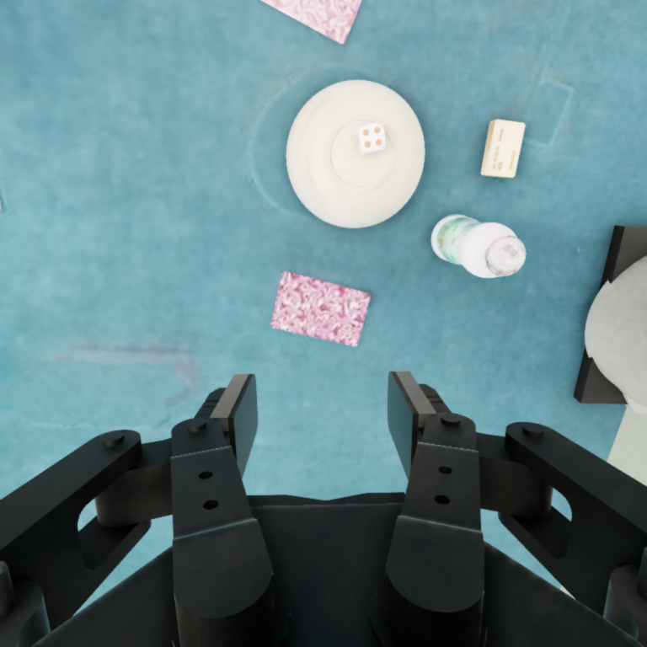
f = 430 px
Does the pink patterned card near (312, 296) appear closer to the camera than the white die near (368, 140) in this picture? no
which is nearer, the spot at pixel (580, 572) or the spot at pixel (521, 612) the spot at pixel (521, 612)
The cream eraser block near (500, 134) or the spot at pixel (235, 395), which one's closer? the spot at pixel (235, 395)
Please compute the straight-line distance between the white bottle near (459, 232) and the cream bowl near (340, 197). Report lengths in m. 0.094 m
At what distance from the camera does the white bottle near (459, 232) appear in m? 0.328 m
